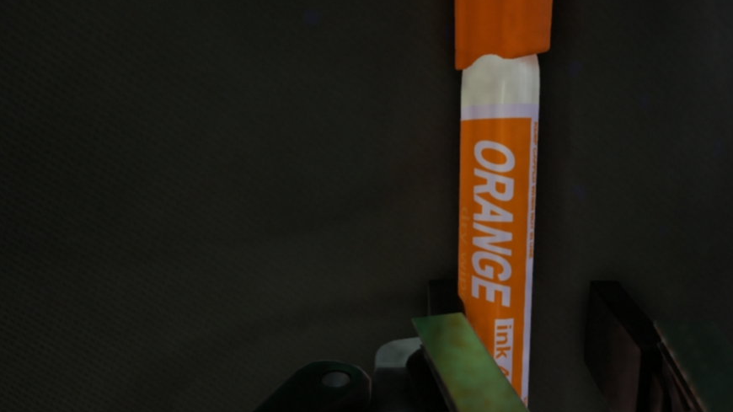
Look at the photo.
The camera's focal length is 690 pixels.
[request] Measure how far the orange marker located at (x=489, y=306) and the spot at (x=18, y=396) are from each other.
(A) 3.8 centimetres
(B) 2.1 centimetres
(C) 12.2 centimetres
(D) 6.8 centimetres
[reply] (C)
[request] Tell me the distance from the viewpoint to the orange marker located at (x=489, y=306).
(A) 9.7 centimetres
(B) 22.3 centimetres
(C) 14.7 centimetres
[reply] (C)
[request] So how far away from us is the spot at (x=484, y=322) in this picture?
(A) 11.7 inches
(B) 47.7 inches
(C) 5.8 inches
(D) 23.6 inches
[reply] (C)
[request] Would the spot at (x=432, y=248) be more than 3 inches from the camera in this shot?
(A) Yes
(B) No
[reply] (A)
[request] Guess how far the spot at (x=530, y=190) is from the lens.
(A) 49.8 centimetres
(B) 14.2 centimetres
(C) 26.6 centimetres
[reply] (B)
